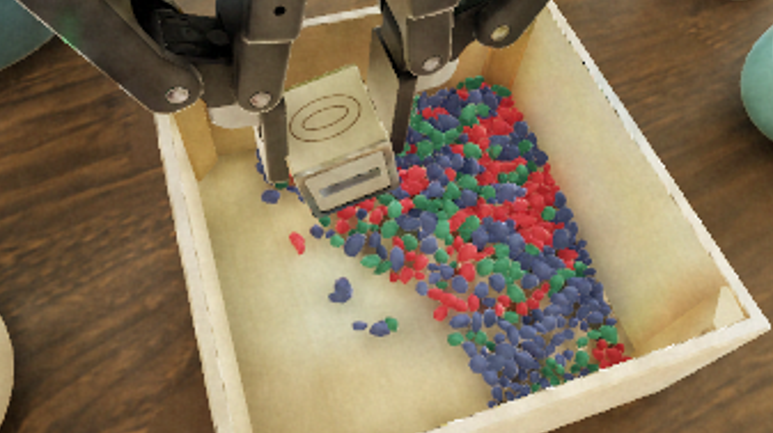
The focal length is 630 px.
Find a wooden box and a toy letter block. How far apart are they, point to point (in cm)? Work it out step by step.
Wooden box: pixel (269, 342), depth: about 20.0 cm
Toy letter block: pixel (347, 134), depth: about 17.8 cm
Offset across the image: about 7.0 cm
Depth offset = 20.0 - 17.8 = 2.2 cm
Total distance = sqrt(offset across the image^2 + depth offset^2) = sqrt(7.0^2 + 2.2^2) = 7.3 cm
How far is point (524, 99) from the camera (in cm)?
23.6
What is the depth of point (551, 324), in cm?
20.5
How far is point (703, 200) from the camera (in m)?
0.24
